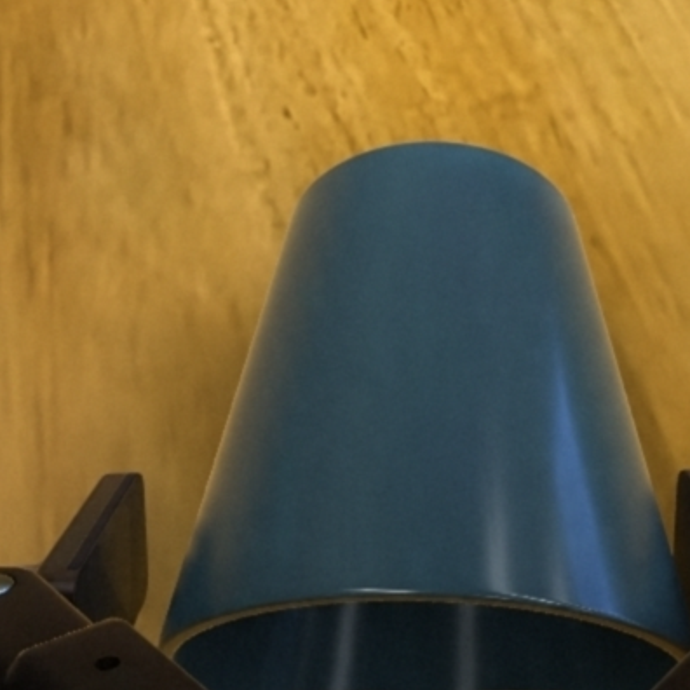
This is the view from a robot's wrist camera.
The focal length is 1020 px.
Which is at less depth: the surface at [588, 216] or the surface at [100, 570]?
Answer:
The surface at [100, 570]
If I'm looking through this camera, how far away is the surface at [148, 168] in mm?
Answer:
236 mm
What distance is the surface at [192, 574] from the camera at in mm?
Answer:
140 mm
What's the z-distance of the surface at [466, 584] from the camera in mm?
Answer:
119 mm
